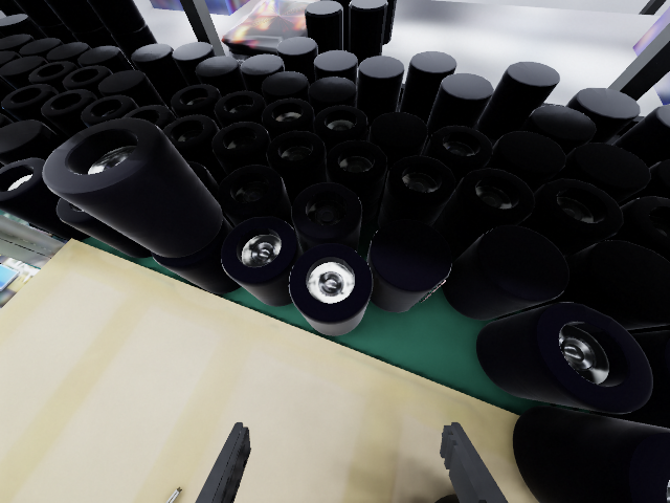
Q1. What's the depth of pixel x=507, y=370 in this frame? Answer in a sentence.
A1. Pixel x=507, y=370 sits about 0.233 meters away.

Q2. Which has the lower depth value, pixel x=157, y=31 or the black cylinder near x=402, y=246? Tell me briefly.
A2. The black cylinder near x=402, y=246, by the look of it.

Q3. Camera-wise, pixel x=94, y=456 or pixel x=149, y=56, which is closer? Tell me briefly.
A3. Should be pixel x=94, y=456.

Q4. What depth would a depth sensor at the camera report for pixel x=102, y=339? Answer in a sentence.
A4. I'd say 0.282 meters.

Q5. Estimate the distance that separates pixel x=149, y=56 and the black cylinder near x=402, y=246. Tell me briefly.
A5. Around 0.670 meters.

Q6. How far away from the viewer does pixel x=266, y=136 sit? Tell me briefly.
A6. Close to 0.338 meters.

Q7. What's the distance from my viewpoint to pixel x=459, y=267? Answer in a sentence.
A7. I'd say 0.276 meters.

